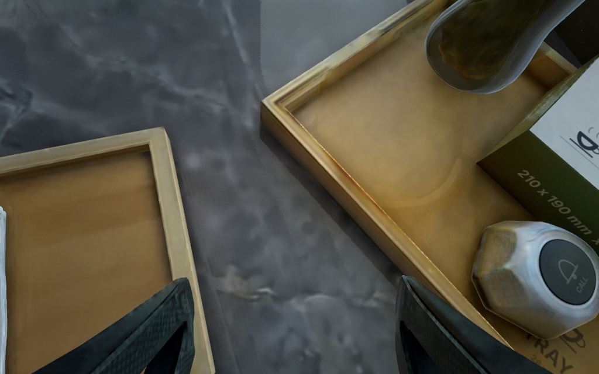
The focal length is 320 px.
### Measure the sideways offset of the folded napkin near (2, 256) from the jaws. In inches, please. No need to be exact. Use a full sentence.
Measured sideways from the fingers, the position of the folded napkin near (2, 256) is 6 in to the left.

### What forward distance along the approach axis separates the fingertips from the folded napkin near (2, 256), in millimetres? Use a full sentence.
In the gripper's forward direction, the gap from the tips to the folded napkin near (2, 256) measures 58 mm.

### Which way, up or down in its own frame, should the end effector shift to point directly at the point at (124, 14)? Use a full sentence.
In gripper coordinates, the vertical direction toward the point at (124, 14) is up.

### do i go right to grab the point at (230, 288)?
nope

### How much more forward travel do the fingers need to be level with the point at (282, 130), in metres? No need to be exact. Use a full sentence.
Projected onto the approach axis, the distance from the fingertips to the point at (282, 130) comes to 0.13 m.

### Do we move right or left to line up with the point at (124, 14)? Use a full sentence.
To line up with the point at (124, 14), the gripper must shift left.

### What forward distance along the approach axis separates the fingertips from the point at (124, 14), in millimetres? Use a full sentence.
Counting only the direction the gripper points, the point at (124, 14) is ahead of the jaw tips by 204 mm.

